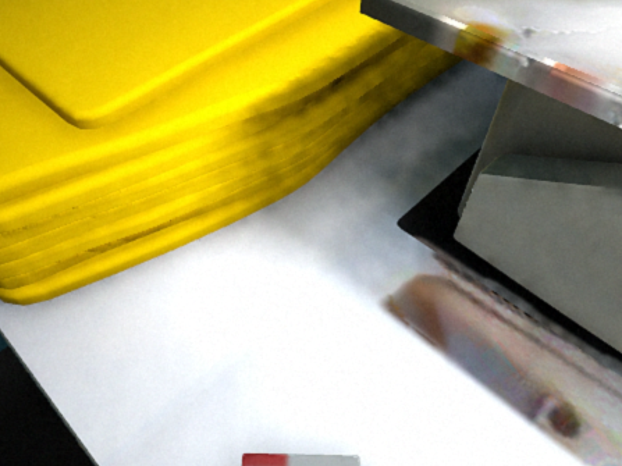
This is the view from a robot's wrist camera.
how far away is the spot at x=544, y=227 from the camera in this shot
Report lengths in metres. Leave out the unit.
0.135
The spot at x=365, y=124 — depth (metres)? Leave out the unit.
0.204
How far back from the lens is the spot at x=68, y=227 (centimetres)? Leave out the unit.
14.1
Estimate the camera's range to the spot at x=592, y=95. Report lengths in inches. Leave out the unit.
3.1
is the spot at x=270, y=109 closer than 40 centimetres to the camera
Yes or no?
Yes
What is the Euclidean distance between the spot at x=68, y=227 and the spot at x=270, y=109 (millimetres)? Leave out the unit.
69
